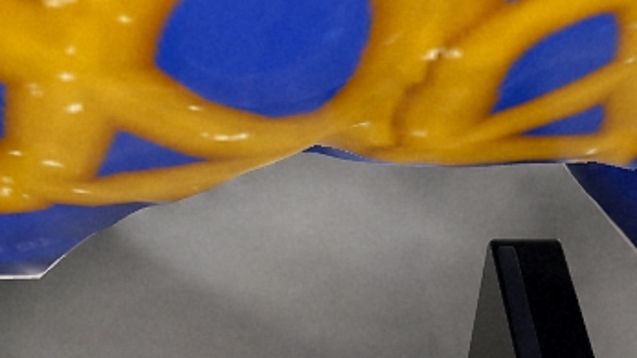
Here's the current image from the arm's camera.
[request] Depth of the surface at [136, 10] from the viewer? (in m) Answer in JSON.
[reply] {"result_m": 0.093}
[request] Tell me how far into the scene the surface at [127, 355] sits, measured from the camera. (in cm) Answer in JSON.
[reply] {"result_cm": 16.8}
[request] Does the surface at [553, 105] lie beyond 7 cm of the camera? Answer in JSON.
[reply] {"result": true}
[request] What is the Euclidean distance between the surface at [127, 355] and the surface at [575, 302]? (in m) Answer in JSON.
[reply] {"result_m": 0.055}
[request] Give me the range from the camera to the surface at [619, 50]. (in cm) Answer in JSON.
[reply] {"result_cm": 10.1}
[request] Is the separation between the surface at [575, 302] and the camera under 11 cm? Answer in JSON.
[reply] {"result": false}
